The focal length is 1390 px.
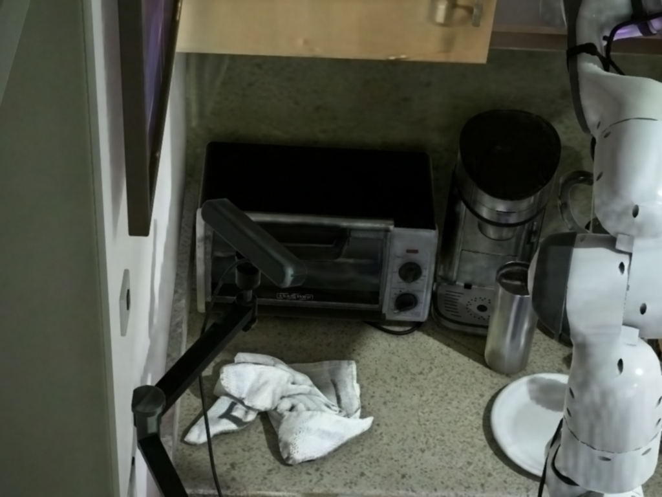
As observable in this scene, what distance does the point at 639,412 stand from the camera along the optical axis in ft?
4.898

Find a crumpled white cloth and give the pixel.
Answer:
[320, 401]

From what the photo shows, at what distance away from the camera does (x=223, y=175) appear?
2313 millimetres

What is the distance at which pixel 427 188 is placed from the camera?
2.321m

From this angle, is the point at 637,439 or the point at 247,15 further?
the point at 247,15

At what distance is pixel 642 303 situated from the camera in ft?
4.879

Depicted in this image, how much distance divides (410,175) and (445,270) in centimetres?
19.4

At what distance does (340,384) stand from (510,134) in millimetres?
487

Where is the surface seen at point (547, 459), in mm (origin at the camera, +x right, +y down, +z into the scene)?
(270, 263, 1744)

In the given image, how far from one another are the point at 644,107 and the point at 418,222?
0.775 metres

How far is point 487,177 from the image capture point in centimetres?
219.1

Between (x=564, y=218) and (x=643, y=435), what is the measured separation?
770 millimetres

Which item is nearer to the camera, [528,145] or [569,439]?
[569,439]

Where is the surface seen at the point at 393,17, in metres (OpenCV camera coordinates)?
(0.085, -0.314, 1.893)

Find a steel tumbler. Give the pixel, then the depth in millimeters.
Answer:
[511, 291], 2278 millimeters

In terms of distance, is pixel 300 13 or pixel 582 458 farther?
pixel 300 13

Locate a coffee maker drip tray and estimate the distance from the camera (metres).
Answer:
(488, 294), 2.423 metres

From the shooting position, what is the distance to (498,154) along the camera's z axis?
2224 mm

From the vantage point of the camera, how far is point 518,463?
215.0cm

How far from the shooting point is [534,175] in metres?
2.198
